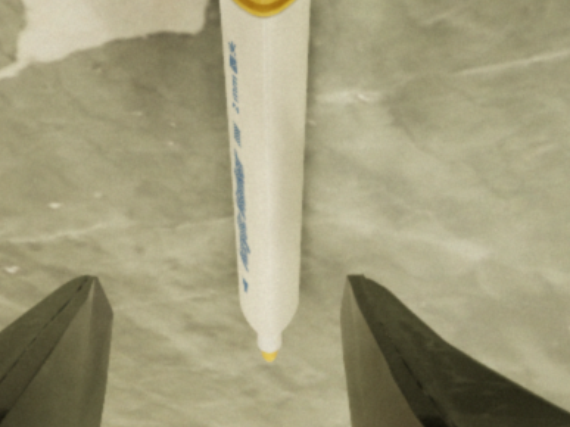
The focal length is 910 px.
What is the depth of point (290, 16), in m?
0.130
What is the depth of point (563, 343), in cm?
21.8
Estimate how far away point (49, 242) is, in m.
0.189
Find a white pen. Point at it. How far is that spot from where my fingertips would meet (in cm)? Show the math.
Where the fingertips would meet: at (223, 272), depth ≈ 14.2 cm
White pen: at (273, 44), depth ≈ 13.1 cm
Ahead = object depth − fingertip depth = 13.1 − 14.2 = -1.1 cm
Right of the fingertips ≈ 0.8 cm
Down from the fingertips ≈ -3.4 cm
Distance = √(ahead² + right² + down²) = √((-1.1)² + 0.8² + (-3.4)²) = 3.7 cm
